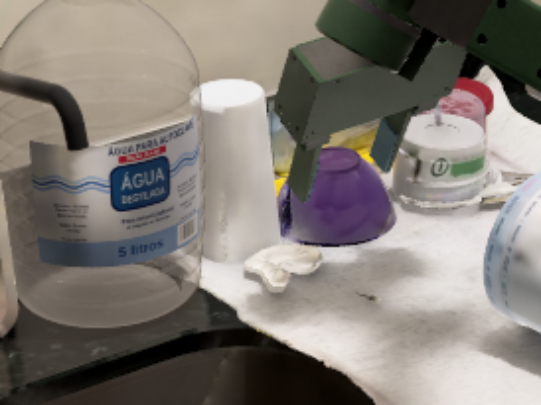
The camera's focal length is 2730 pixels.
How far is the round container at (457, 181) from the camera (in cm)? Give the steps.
Physical size ≈ 5.4 cm
Edges: (456, 148), (459, 209)
Size in pixels = sqrt((459 - 456)^2 + (209 - 148)^2) = 61 px
Depth = focal length * physical size / size in pixels = 2730 * 5.4 / 61 = 241.7 cm
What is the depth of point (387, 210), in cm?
240.3
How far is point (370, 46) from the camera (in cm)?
173.3
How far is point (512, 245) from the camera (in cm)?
215.2
